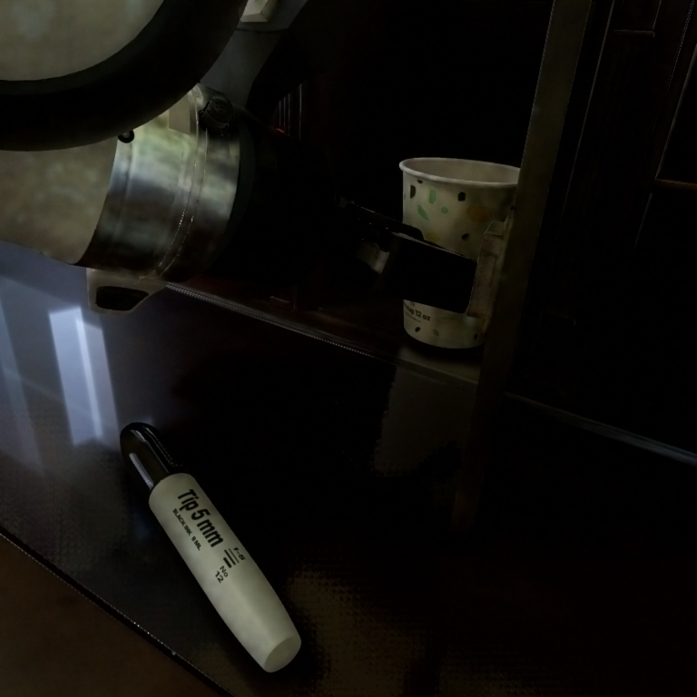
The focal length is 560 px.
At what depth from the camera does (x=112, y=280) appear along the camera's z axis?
248 millimetres

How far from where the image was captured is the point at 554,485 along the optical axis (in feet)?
0.878

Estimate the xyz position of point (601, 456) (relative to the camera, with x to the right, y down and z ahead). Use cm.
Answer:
(13.2, 5.6, 29.1)

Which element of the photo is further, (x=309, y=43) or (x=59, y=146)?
(x=309, y=43)

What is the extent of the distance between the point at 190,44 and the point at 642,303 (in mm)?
480

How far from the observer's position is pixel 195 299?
1.449 ft

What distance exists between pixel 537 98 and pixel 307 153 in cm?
12.8

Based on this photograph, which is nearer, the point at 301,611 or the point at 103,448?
the point at 301,611

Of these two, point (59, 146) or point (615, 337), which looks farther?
point (615, 337)

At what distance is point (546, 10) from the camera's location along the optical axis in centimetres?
47.5

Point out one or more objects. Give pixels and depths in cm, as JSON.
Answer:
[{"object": "small cabinet door", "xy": [518, 247], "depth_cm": 17.1}]

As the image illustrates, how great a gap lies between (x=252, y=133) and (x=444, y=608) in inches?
7.94

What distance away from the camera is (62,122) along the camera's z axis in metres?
0.108

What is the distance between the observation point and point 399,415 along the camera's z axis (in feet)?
1.027

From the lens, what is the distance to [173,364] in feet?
1.139

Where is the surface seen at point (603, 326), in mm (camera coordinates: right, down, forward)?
(141, -12, 307)

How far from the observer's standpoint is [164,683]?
6.80 inches

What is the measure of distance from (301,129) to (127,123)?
0.261m
